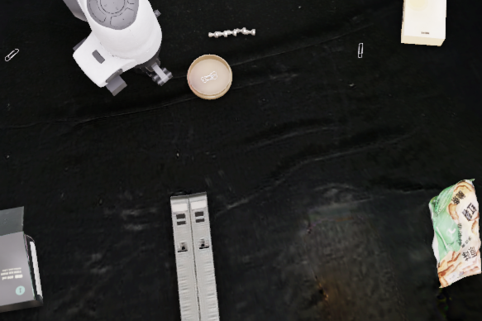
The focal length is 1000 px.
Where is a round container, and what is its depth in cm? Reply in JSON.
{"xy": [224, 72], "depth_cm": 171.3}
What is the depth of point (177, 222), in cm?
162.5
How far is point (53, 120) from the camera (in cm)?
167.0
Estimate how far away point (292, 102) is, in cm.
171.1
